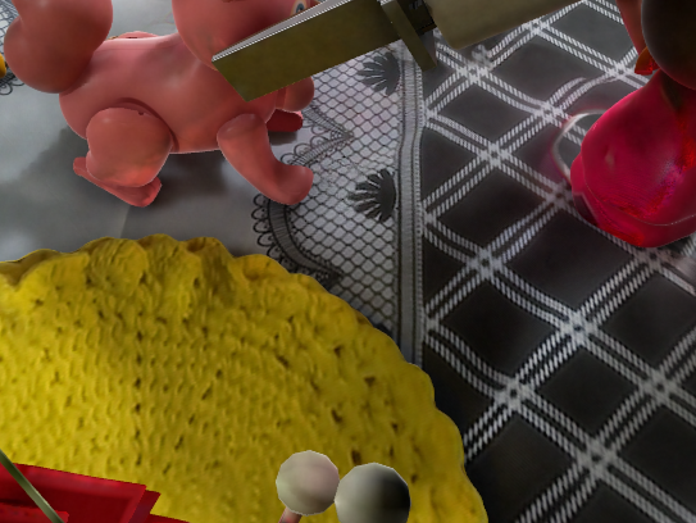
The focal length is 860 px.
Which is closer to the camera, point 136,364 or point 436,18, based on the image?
point 436,18

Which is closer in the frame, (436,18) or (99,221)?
(436,18)

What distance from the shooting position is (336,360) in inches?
15.56

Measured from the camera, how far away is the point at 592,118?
0.523 m

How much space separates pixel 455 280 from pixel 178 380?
15.0 centimetres

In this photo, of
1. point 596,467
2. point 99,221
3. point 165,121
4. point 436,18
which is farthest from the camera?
point 99,221

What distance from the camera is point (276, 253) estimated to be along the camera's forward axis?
44.2cm

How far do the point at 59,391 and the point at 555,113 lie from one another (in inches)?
12.89

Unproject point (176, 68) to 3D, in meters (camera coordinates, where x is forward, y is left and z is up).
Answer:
(0.411, 0.082, 0.092)

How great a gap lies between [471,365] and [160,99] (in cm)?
19.6

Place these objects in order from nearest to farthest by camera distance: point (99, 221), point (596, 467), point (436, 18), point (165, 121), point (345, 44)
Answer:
point (436, 18)
point (345, 44)
point (596, 467)
point (165, 121)
point (99, 221)

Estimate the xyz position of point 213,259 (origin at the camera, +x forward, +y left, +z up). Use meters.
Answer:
(0.419, 0.066, 0.001)

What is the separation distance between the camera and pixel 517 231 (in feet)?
1.524

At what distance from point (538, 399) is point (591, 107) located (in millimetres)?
211

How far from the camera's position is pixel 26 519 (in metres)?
0.146

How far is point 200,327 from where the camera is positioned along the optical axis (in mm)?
399

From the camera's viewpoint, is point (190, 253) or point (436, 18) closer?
point (436, 18)

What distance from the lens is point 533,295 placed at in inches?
17.30

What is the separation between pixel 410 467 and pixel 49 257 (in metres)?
0.199

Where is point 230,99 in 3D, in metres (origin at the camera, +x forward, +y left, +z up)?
(0.412, 0.057, 0.078)

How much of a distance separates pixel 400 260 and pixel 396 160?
0.071 meters

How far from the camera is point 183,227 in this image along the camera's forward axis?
0.447 metres

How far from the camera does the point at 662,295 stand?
0.446m
